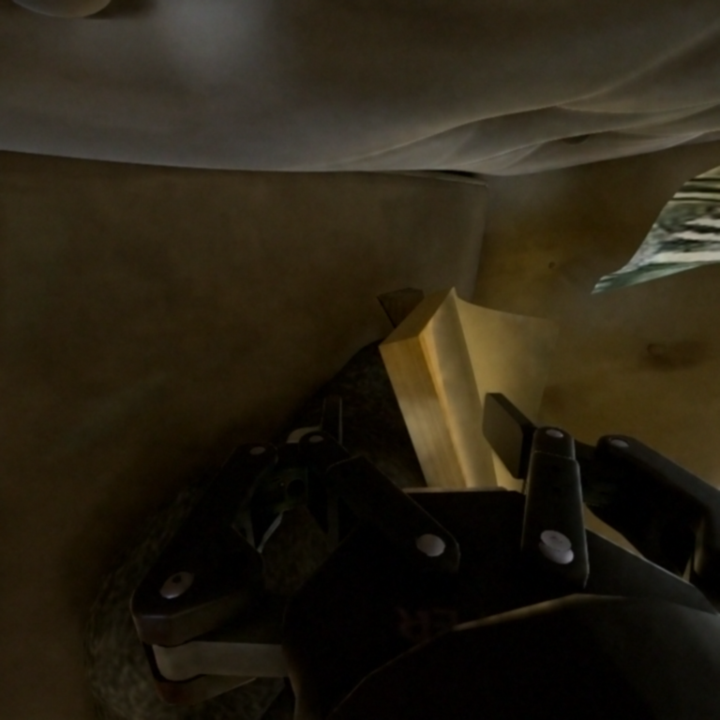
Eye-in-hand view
Tell which is farther away: pixel (589, 209) or the striped cloth near (693, 241).
=> pixel (589, 209)
Identify whichever of pixel (499, 502) and pixel (45, 373) lies farther from the camera.
=> pixel (45, 373)
I'd like the distance from the camera to pixel (248, 62). Give it in centimetres. Leave out the unit.
=> 8.0
